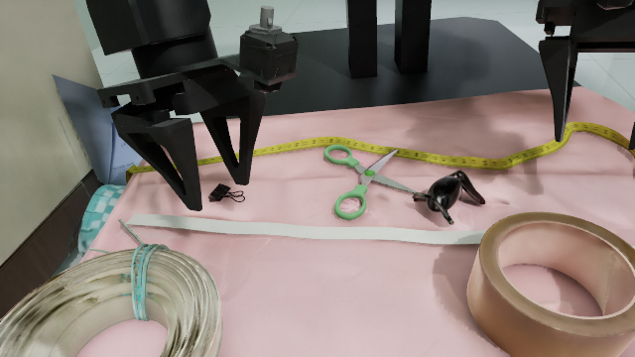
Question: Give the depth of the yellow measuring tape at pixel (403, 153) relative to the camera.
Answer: 45.5 cm

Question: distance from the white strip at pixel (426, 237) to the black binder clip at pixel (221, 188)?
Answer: 21.0 cm

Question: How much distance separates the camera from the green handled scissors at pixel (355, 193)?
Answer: 40.1 cm

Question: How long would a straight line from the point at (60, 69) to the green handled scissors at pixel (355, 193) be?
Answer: 60.6 cm

